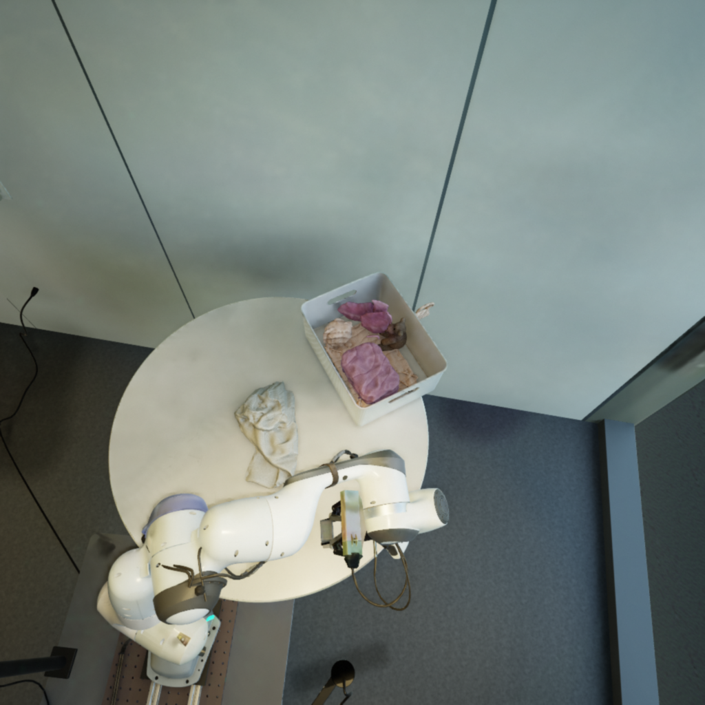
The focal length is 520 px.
Report the depth value at the pink cloth at pixel column 381, row 382. Answer in m.
Around 1.51m.
Checking: how far is the spot at pixel column 129, row 579 from my camera right now? Answer in m.
The spot at pixel column 129, row 579 sits about 0.90m away.
Which sits further from the lens, the beige cloth at pixel column 275, row 418 or the spot at pixel column 321, row 697?
The beige cloth at pixel column 275, row 418, it's more distant.
Would you say the spot at pixel column 56, row 454 sits under 5.2m away from the camera? Reply YES or NO.
YES
How far would I have to move to get from the beige cloth at pixel column 275, row 418 to the pink cloth at pixel column 381, row 382 in a straight line? Answer in m.
Somewhere around 0.32m.
Any idea how far the spot at pixel column 356, row 6 is from the spot at pixel column 56, row 454? Answer in m.
Looks like 2.39m.
Okay, the spot at pixel column 356, row 6 versus the spot at pixel column 292, row 431: which one's closer to the camera?
The nearer one is the spot at pixel column 356, row 6.
